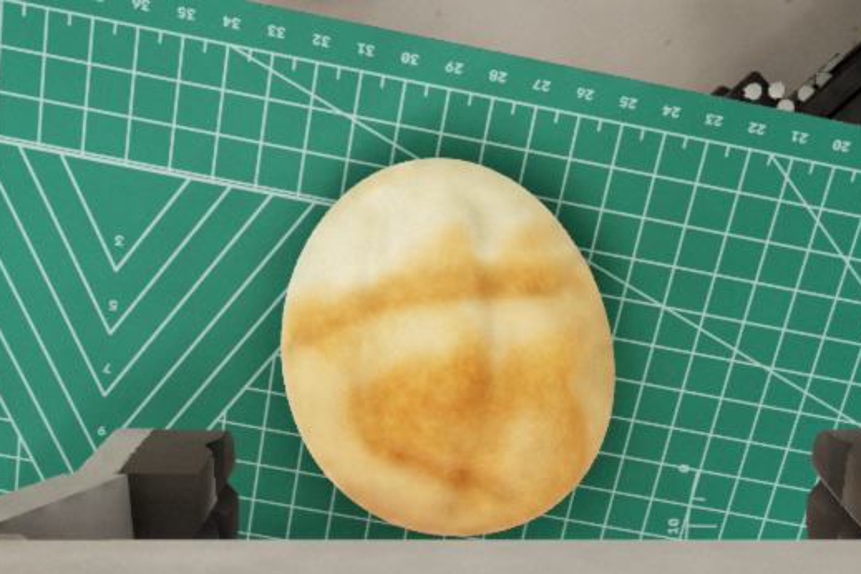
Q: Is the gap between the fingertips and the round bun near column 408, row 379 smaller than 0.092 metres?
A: Yes.
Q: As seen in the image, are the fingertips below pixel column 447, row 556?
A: No.
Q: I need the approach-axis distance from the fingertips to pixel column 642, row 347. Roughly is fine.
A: 0.10 metres.
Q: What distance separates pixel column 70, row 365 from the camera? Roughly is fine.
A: 0.24 metres.
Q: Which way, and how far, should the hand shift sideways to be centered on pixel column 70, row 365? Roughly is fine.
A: 0.10 metres to the left.
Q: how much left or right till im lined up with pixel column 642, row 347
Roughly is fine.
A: 0.04 metres to the right.
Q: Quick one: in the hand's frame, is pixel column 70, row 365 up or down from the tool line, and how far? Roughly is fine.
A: 0.02 metres down.
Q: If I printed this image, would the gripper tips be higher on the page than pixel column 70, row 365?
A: No.
